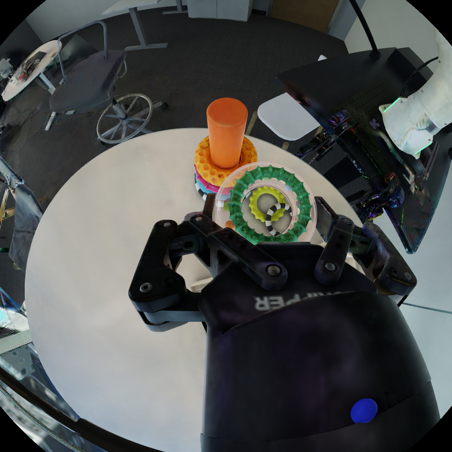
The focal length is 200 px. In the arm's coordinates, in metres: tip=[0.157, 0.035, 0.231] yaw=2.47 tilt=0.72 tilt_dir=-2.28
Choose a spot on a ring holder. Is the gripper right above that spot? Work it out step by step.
Ring holder: at (231, 138)
Spot straight below the gripper: (242, 225)
Gap right in the picture ≈ -0.028 m
Gap up in the picture ≈ 0.064 m
Picture right, in the arm's axes = (cos(yaw), sin(yaw)) = (cos(2.47), sin(2.47)) = (-0.783, 0.622)
Picture up, in the arm's axes = (-sin(yaw), cos(yaw)) = (-0.622, -0.783)
Move = gap right × picture right + gap up × picture up = -0.028 × (-0.783, 0.622) + 0.064 × (-0.622, -0.783) = (-0.018, -0.068) m
Target = tip + move = (0.157, 0.035) + (-0.018, -0.068) = (0.139, -0.033) m
Distance to move = √((-0.018)² + (-0.068)²) = 0.070 m
Lined up (within 0.02 m)? 0.070 ≥ 0.02, so no
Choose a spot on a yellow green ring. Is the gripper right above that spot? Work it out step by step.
Yellow green ring: at (274, 192)
Spot straight below the gripper: (242, 225)
Gap right in the picture ≈ 0.057 m
Gap up in the picture ≈ 0.060 m
Picture right, in the arm's axes = (cos(yaw), sin(yaw)) = (cos(2.47), sin(2.47)) = (-0.783, 0.622)
Picture up, in the arm's axes = (-sin(yaw), cos(yaw)) = (-0.622, -0.783)
Move = gap right × picture right + gap up × picture up = 0.057 × (-0.783, 0.622) + 0.060 × (-0.622, -0.783) = (-0.082, -0.012) m
Target = tip + move = (0.157, 0.035) + (-0.082, -0.012) = (0.075, 0.023) m
Distance to move = √((-0.082)² + (-0.012)²) = 0.083 m
Lined up (within 0.02 m)? 0.083 ≥ 0.02, so no
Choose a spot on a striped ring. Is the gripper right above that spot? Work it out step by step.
Striped ring: at (268, 222)
Spot straight below the gripper: (242, 225)
Gap right in the picture ≈ 0.040 m
Gap up in the picture ≈ 0.004 m
Picture right, in the arm's axes = (cos(yaw), sin(yaw)) = (cos(2.47), sin(2.47)) = (-0.783, 0.622)
Picture up, in the arm's axes = (-sin(yaw), cos(yaw)) = (-0.622, -0.783)
Move = gap right × picture right + gap up × picture up = 0.040 × (-0.783, 0.622) + 0.004 × (-0.622, -0.783) = (-0.034, 0.022) m
Target = tip + move = (0.157, 0.035) + (-0.034, 0.022) = (0.123, 0.057) m
Distance to move = √((-0.034)² + 0.022²) = 0.040 m
Lined up (within 0.02 m)? 0.040 ≥ 0.02, so no
